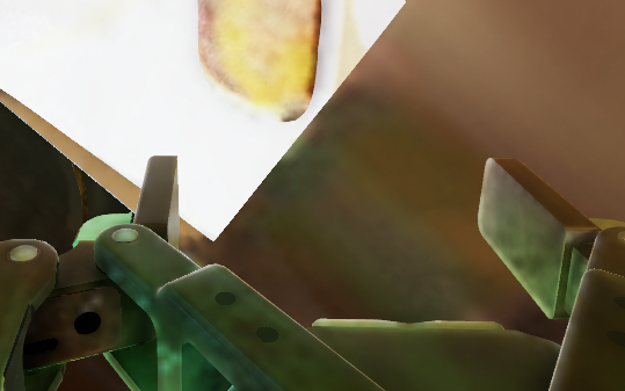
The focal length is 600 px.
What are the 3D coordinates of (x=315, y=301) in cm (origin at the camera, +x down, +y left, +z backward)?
(6.0, 0.1, -38.1)

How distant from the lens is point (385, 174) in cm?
35.0

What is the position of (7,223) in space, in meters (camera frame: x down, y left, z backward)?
(0.034, 0.342, -0.636)

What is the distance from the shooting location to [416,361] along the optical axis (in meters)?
0.096

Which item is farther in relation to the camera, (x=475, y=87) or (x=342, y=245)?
(x=342, y=245)

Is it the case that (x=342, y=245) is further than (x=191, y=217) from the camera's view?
Yes

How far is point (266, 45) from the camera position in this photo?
29.7 centimetres

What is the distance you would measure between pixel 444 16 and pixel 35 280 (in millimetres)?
266

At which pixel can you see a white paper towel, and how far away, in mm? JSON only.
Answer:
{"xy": [72, 0], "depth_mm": 274}

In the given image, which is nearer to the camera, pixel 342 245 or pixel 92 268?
pixel 92 268

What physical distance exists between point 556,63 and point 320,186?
0.136 meters

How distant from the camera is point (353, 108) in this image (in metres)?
0.329

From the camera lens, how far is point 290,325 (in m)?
0.088

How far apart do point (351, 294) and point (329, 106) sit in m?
0.119

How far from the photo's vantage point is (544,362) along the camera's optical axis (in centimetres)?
9.9

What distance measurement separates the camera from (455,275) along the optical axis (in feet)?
1.266

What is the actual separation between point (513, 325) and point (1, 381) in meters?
0.365

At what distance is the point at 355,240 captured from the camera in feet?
1.201
